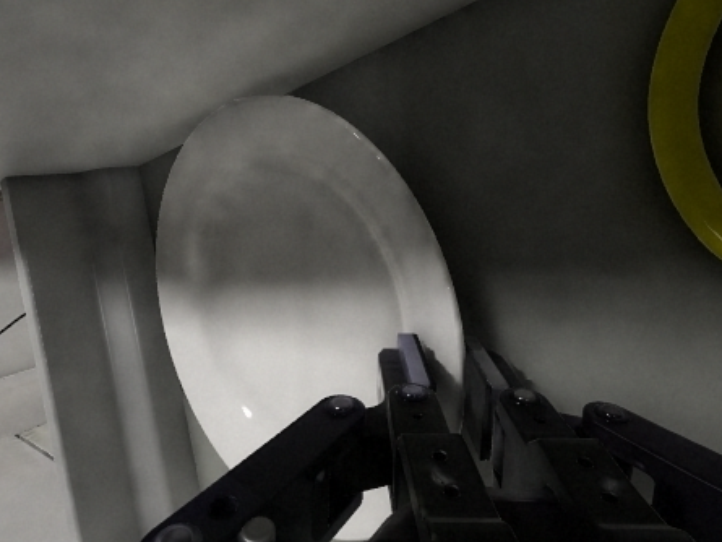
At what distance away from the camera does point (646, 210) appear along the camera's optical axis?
12.8cm

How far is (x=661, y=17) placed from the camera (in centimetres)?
11.6

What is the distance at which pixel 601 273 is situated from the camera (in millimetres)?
138

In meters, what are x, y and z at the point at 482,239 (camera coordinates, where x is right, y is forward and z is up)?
(0.039, 0.159, 0.011)

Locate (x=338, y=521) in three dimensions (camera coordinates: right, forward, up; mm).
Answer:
(-5, 112, -55)

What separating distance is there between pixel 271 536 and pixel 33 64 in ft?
0.440

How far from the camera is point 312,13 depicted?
0.422ft

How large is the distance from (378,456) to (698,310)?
8.8 centimetres

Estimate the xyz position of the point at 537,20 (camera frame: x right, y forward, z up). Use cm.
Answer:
(5.0, 13.3, 7.2)

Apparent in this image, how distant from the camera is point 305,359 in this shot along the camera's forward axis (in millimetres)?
220

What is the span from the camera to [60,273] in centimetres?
27.5

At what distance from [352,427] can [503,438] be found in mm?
39

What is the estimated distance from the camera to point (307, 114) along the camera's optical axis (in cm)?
16.8

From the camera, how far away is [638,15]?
0.389 feet

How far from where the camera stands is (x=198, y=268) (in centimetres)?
25.4

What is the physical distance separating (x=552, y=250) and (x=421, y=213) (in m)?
0.040

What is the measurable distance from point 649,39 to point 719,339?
76 mm
